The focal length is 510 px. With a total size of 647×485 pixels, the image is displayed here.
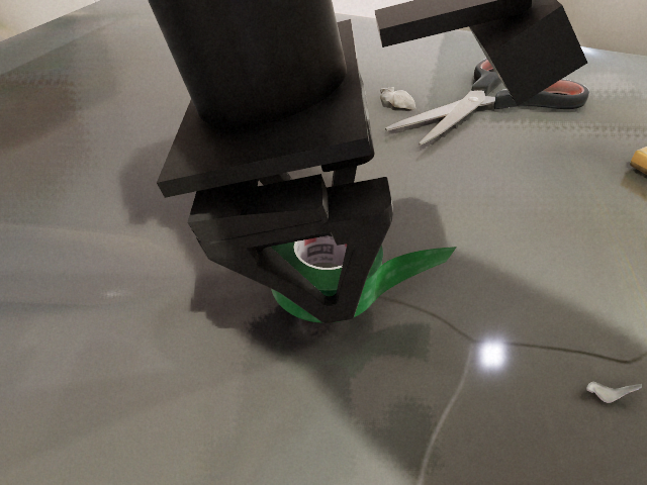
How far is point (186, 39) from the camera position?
155 mm

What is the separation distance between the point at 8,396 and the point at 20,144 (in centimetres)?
22.3

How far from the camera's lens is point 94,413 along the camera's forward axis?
8.49 inches

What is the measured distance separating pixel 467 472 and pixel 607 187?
24.3 centimetres

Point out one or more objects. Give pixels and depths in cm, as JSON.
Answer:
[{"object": "small white curved scrap", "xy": [615, 395], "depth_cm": 22.4}]

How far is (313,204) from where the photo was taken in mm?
167

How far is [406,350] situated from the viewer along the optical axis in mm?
244

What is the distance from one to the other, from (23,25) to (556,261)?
673 millimetres

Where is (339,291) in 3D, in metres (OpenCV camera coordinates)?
(0.007, 0.020, 0.213)

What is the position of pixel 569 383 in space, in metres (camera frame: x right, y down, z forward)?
(0.112, 0.064, 0.231)

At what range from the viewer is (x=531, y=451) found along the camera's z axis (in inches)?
8.14

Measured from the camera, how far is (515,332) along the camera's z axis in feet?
0.830

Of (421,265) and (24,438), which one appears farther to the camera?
(421,265)

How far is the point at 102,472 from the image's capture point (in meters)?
0.197

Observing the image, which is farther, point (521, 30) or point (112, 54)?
point (112, 54)

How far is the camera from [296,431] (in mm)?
211

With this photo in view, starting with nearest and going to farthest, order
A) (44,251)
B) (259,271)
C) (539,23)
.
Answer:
(539,23), (259,271), (44,251)

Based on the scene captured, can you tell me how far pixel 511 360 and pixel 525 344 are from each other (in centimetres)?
1.4
